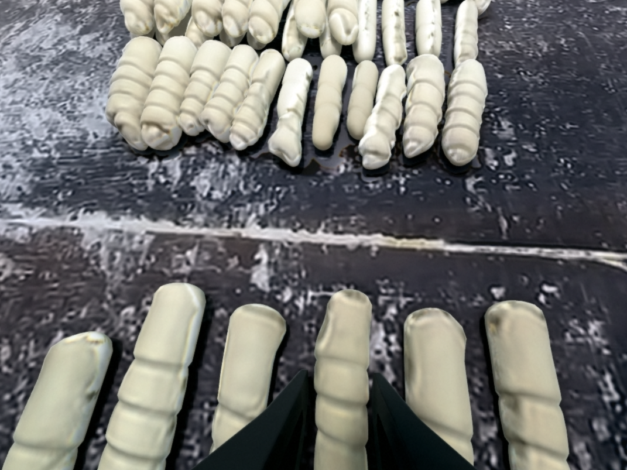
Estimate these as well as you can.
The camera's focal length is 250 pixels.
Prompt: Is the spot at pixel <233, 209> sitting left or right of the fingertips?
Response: Left.

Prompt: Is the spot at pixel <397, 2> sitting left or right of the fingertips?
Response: Right.

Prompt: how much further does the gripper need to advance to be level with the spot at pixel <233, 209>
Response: 6.5 cm.

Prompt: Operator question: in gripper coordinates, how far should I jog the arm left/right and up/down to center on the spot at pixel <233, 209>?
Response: 6.4 cm to the left, 6.4 cm up.

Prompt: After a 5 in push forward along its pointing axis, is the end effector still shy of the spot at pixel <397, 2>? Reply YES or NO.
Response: YES.

